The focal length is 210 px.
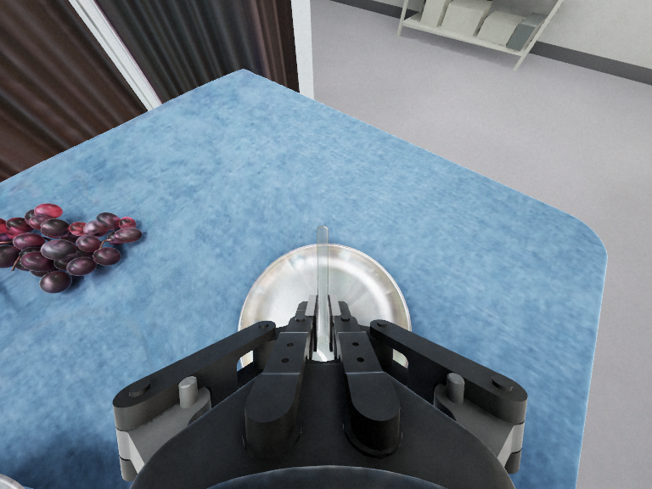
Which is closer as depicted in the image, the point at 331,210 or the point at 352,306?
the point at 352,306

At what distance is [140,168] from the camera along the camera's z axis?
266 millimetres

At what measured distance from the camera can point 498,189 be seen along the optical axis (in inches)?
10.00

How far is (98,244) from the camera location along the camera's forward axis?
0.19 m

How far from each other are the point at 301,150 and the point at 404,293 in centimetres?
22.5

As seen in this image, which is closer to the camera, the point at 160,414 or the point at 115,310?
the point at 160,414

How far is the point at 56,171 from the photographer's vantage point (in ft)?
0.86

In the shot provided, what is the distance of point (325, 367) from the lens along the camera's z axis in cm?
7.6

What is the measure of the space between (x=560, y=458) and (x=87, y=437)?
0.33 m

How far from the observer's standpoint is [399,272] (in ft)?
0.66

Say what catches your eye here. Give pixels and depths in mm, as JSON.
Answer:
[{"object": "dark red grapes", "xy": [50, 253], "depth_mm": 174}]

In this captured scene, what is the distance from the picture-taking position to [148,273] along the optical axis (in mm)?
200

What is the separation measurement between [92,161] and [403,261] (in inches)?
16.13

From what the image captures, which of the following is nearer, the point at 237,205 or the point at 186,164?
the point at 237,205

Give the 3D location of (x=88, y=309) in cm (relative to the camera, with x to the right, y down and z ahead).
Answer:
(-21.1, 5.8, 18.4)

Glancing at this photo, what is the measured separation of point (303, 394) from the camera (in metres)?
0.06

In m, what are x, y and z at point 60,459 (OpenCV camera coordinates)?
(-0.178, 0.144, 0.138)

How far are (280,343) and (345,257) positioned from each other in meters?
0.13
